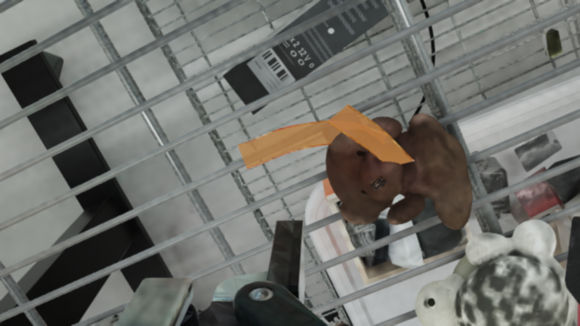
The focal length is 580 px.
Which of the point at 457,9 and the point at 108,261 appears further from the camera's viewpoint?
the point at 108,261

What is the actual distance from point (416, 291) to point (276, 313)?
2.176 feet

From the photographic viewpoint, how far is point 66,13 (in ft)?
3.072

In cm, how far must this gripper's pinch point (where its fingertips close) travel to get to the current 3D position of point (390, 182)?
4.4

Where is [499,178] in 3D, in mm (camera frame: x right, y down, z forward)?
(229, 17, 633)

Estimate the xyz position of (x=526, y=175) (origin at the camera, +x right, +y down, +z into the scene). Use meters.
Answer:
(0.280, 0.015, 0.686)

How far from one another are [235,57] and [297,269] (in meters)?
0.124

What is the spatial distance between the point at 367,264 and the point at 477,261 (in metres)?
0.449

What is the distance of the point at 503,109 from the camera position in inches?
25.81

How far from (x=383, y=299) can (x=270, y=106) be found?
0.385 metres

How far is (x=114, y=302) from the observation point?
1110 mm

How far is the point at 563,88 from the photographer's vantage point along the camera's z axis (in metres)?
0.644

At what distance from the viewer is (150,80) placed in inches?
38.04

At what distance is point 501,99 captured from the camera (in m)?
0.234

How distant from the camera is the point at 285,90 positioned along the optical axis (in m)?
0.237

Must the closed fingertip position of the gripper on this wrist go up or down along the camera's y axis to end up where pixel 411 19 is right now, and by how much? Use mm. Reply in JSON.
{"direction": "up", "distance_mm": 78}

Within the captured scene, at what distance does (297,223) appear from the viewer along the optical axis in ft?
0.511

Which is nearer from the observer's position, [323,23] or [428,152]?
[428,152]

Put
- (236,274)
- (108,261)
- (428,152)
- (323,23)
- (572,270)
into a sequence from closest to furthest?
(572,270), (428,152), (236,274), (323,23), (108,261)

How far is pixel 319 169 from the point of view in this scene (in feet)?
3.296

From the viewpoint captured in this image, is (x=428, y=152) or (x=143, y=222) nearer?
(x=428, y=152)

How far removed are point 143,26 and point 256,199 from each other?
13.71 inches

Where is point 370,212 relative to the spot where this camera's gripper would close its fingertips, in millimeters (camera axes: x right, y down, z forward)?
(-9, -3, 58)

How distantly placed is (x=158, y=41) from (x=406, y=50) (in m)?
0.106

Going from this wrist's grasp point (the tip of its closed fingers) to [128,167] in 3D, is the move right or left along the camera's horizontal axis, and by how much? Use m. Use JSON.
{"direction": "left", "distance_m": 0.111}

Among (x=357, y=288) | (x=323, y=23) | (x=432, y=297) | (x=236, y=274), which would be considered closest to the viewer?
(x=432, y=297)

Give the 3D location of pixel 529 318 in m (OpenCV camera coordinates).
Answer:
(0.093, 0.060, 0.224)
